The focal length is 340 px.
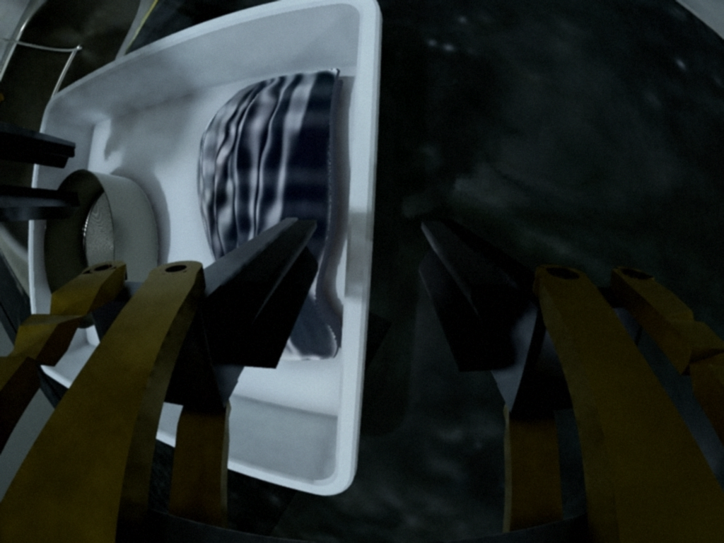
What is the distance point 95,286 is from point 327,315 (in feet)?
0.445

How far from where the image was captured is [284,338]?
0.256 ft

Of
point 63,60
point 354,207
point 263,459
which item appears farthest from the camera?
point 63,60

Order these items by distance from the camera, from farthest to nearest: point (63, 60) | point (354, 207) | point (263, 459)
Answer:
point (63, 60)
point (263, 459)
point (354, 207)

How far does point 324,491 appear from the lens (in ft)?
0.456

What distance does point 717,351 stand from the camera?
0.025 meters

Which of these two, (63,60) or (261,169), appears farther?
(63,60)

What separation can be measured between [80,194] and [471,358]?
306mm

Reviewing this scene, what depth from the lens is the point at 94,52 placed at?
0.462 metres

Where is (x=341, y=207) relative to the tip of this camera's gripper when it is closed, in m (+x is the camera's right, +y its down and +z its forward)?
(-0.014, -0.025, 0.052)

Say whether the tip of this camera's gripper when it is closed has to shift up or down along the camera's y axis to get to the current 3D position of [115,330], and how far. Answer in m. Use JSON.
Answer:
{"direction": "down", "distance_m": 0.017}

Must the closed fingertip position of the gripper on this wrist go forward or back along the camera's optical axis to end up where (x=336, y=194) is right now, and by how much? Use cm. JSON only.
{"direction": "forward", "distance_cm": 4.6}

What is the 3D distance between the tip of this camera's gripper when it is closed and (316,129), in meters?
0.075

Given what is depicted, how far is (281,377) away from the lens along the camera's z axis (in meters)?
0.198

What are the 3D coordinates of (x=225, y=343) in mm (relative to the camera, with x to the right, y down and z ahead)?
(-26, 14, 61)

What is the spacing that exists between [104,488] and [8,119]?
3.038ft

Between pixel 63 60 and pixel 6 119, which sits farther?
pixel 63 60

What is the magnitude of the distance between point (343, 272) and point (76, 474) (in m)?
0.172

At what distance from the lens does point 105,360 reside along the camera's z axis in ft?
0.085

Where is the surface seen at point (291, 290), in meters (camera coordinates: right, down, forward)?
(-0.020, 0.006, 0.096)

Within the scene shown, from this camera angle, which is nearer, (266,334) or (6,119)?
(266,334)

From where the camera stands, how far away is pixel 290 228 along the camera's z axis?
111 millimetres

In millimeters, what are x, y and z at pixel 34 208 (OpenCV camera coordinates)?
(-213, -41, 146)

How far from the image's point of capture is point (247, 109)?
17.0 cm

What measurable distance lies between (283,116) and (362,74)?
0.060 m

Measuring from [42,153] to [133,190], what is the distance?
3.45 inches

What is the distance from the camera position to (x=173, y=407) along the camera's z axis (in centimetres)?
18.4
